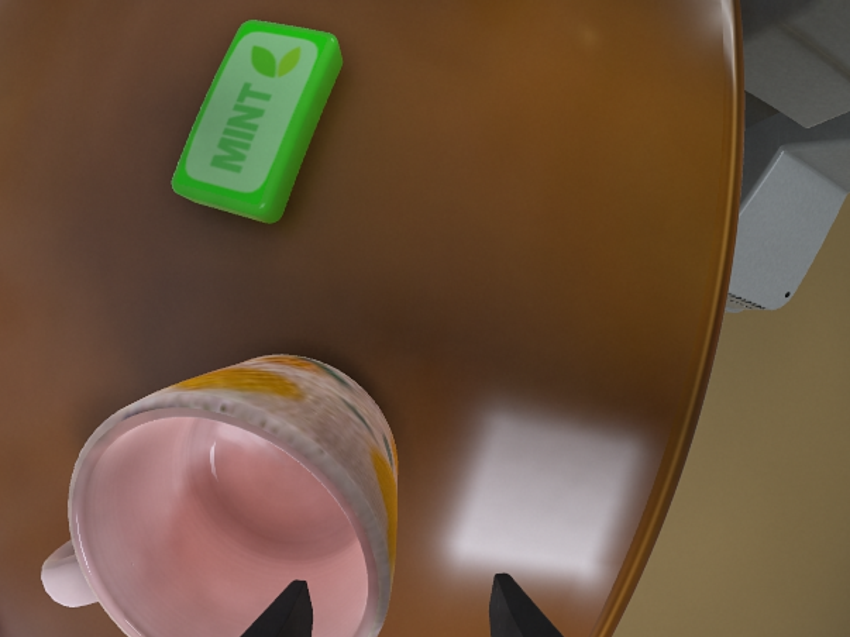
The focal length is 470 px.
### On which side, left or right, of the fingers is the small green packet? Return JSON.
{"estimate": "left"}

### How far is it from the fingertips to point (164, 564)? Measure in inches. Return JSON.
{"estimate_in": 3.8}

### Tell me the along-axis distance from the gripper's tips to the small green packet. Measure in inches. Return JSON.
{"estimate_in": 4.3}

